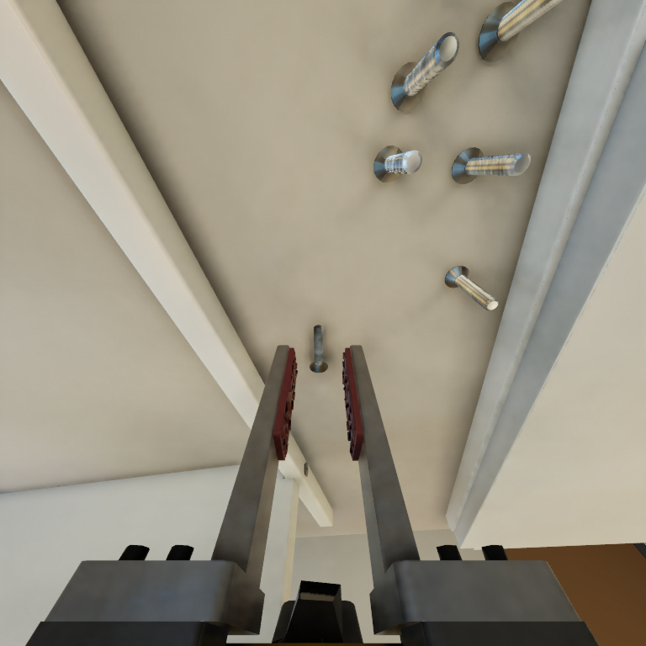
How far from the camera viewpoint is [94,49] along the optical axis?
62 millimetres

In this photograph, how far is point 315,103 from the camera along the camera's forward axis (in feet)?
0.225

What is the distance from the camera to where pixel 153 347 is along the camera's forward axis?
0.407 ft

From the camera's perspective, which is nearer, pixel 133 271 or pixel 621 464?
pixel 133 271

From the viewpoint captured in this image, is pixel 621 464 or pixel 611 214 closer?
pixel 611 214

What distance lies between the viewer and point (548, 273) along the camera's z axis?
0.272 ft

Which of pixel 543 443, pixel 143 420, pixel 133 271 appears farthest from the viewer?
pixel 143 420

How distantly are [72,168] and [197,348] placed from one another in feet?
0.229

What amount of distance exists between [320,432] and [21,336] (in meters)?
0.186

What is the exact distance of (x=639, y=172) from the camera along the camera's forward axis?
0.056 meters

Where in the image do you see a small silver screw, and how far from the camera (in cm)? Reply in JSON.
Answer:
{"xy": [485, 299], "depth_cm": 7.9}

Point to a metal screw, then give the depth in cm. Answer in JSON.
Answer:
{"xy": [317, 368], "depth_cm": 12.0}

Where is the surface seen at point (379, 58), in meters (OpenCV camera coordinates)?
(0.016, -0.075, 0.063)

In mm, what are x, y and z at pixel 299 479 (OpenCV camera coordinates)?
(-19, 128, 181)

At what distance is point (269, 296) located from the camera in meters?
0.106

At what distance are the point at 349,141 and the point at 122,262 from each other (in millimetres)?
104

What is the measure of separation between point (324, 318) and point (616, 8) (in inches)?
4.56

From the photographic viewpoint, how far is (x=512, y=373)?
112 mm

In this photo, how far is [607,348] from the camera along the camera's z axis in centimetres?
8.4
